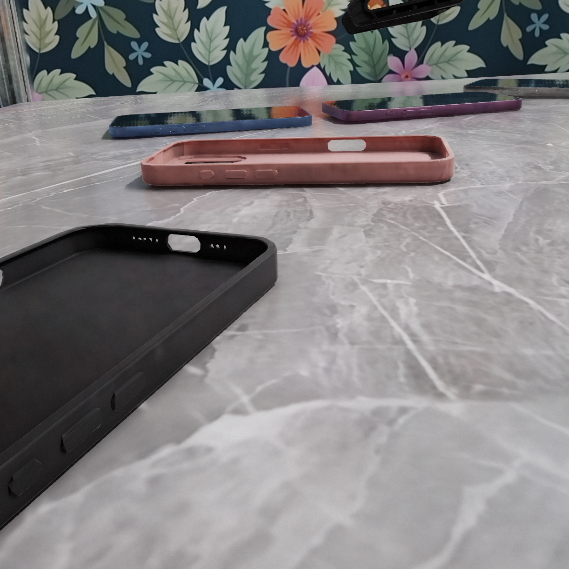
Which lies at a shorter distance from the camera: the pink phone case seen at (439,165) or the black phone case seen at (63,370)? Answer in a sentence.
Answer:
The closer one is the black phone case.
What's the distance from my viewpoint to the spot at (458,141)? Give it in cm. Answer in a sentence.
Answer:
The camera is 40.7 centimetres from the spot at (458,141).
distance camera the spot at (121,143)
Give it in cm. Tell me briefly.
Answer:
Estimated at 46.5 centimetres.
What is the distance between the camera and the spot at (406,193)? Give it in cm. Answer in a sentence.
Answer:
The spot at (406,193) sits about 29.3 centimetres away.
